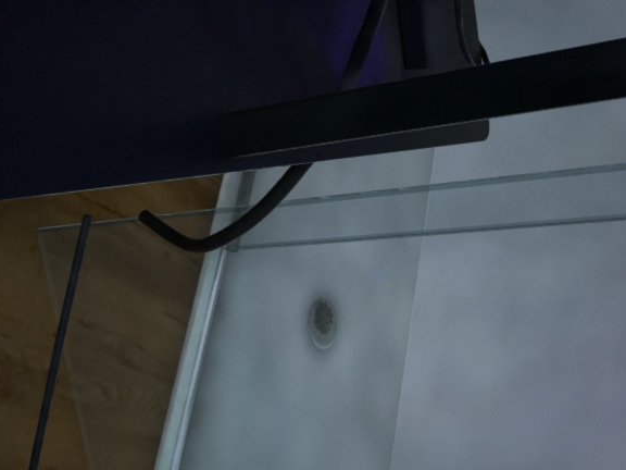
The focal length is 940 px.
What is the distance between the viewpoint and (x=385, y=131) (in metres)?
0.48

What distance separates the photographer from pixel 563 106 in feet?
1.41

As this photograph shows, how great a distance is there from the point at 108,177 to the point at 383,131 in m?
0.14

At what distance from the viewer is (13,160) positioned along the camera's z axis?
1.375 feet

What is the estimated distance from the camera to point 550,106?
43.3 cm

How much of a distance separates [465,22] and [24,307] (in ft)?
2.60

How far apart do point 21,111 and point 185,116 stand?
111 mm

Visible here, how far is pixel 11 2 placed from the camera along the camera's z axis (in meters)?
0.42

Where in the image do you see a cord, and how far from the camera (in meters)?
[362,46], 0.613 meters

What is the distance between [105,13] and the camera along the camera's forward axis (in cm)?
47.4

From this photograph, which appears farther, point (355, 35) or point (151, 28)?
point (355, 35)

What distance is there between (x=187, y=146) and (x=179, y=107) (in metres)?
0.02

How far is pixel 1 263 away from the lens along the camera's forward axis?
1.31 meters

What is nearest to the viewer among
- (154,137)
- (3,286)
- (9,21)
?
(9,21)

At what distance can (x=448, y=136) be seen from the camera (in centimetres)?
79.5

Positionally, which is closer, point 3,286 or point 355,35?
point 355,35

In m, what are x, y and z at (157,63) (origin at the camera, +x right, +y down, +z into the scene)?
(-0.083, -0.092, 0.502)

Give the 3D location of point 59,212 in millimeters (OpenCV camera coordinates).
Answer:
(-378, -33, 1399)
